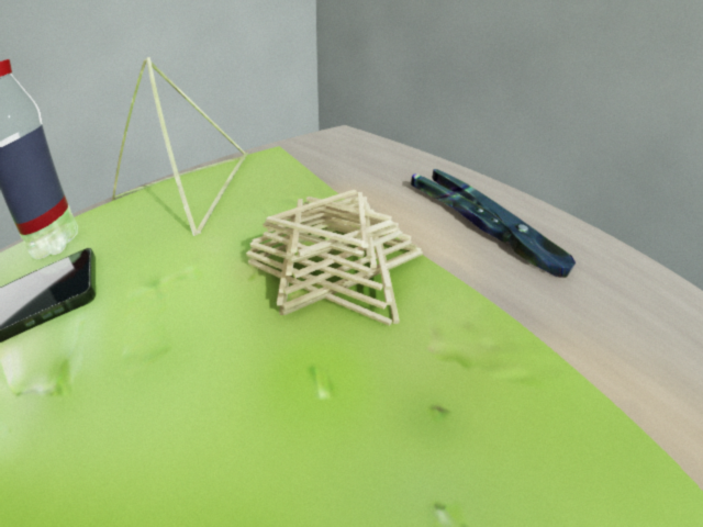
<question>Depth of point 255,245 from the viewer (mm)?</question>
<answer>266 mm</answer>
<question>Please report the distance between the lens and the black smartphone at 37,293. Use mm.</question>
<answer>227 mm</answer>
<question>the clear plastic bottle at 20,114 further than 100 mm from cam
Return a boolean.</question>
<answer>true</answer>
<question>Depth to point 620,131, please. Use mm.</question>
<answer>649 mm</answer>
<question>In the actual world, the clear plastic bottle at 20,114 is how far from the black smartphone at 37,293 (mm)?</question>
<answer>168 mm</answer>
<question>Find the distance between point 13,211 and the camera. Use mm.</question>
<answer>237 mm</answer>
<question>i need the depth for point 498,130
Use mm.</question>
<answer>948 mm</answer>
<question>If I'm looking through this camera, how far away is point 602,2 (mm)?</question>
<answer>523 mm</answer>
